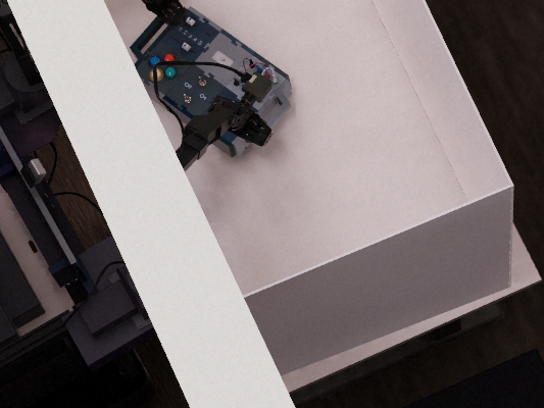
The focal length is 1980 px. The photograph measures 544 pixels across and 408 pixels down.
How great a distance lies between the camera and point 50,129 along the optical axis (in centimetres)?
460.0

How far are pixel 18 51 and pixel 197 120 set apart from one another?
487 mm

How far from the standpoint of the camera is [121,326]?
174.13 inches

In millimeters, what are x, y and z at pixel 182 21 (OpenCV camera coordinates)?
(-204, -415, 4513)

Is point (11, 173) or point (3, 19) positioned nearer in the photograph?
point (3, 19)

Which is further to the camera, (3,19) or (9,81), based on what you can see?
(9,81)

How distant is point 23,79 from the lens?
4562 mm

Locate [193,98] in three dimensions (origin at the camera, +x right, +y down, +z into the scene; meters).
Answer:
(-0.183, -0.246, 4.611)

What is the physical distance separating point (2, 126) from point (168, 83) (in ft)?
1.315

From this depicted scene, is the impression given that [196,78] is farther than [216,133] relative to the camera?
Yes

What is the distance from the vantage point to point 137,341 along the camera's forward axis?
4434 millimetres

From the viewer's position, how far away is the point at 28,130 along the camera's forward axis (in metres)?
4.606

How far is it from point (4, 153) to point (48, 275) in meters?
0.307

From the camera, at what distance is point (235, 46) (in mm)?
4644

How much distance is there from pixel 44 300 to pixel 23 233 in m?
0.178

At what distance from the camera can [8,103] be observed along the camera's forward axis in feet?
15.057

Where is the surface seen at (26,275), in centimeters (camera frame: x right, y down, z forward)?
(-57.9, 16.9, 466.6)

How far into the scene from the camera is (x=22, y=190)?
4592 millimetres

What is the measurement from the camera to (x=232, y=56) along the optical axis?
4636 millimetres

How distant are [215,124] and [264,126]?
0.588 ft

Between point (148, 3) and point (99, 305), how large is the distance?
2.296 ft
